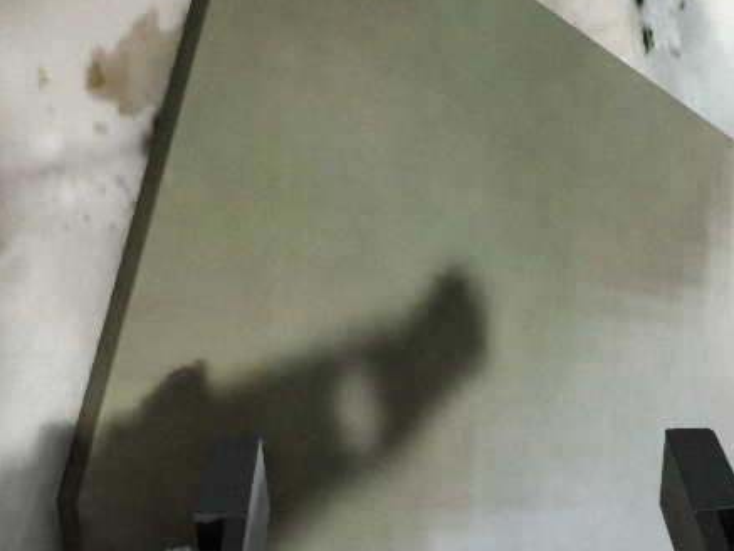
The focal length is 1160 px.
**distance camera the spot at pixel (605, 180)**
11.9 inches.

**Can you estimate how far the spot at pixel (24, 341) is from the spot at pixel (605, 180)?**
6.4 inches.

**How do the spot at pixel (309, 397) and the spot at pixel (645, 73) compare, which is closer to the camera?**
The spot at pixel (309, 397).

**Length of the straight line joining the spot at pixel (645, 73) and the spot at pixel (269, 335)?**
6.4 inches.

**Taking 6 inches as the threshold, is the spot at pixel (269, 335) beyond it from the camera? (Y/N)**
Y.

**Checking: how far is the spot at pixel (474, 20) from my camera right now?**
10.6 inches.

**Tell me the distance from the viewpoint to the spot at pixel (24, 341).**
7.8 inches.

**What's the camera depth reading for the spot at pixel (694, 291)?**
12.9 inches.

